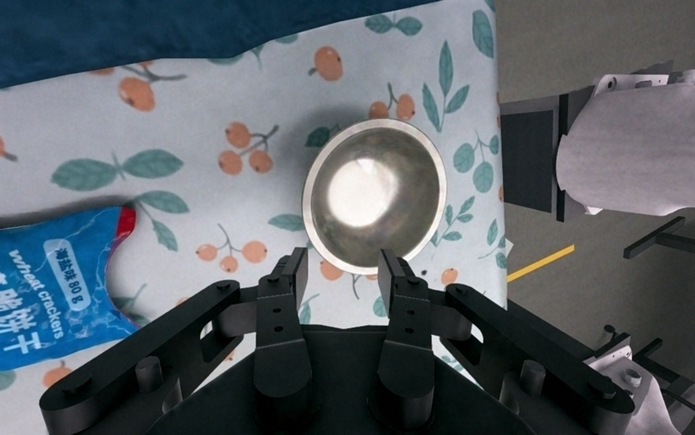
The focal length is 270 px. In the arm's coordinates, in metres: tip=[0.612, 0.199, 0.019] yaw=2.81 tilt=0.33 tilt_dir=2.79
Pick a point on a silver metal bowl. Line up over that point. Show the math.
Silver metal bowl: pixel (399, 202)
Going straight down, the gripper lands at: (315, 230)
Offset right in the image ≈ 0.098 m
Offset up in the image ≈ 0.010 m
Image right, in the arm's axes = (cos(yaw), sin(yaw)) = (cos(2.81), sin(2.81)) = (-0.946, 0.326)
Image up, in the arm's axes = (-sin(yaw), cos(yaw)) = (-0.326, -0.946)
Move = offset right × image right + offset up × image up = 0.098 × (-0.946, 0.326) + 0.010 × (-0.326, -0.946) = (-0.096, 0.022) m
New position = tip + move = (0.612, 0.199) + (-0.096, 0.022) = (0.516, 0.221) m
Distance to move = √((-0.096)² + 0.022²) = 0.098 m
Lined up before moving (within 0.02 m)? 0.098 ≥ 0.02, so no
